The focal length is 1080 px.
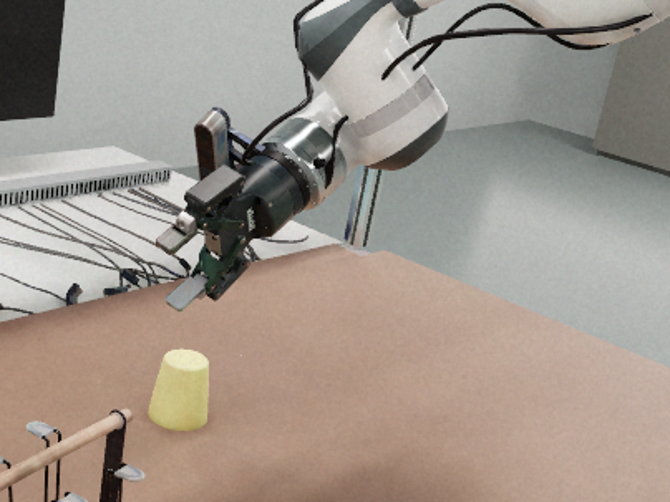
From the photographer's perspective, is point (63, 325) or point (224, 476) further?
point (63, 325)

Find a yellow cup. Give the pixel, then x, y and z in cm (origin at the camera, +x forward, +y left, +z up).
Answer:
[189, 408], at (134.3, 18.2, -19.7)

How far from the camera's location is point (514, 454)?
1460mm

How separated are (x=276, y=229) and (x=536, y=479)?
0.548 metres

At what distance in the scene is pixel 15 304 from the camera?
1640mm

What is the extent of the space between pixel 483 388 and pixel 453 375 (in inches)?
2.02

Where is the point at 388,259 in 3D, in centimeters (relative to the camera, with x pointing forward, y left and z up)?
(212.5, -10.4, -1.6)

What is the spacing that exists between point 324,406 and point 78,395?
33.4cm

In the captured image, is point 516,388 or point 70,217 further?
point 70,217

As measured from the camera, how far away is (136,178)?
2.288m

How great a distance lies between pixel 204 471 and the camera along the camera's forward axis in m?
1.271

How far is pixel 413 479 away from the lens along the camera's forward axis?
1.347 m

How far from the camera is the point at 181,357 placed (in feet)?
4.443

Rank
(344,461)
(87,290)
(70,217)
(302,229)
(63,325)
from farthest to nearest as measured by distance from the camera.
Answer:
(302,229)
(70,217)
(87,290)
(63,325)
(344,461)

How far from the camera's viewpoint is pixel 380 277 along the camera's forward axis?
6.617 ft

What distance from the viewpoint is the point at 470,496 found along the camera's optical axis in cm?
133.7

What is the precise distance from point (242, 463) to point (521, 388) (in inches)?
21.13

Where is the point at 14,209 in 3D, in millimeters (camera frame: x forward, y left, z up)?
(2040, 619, 80)
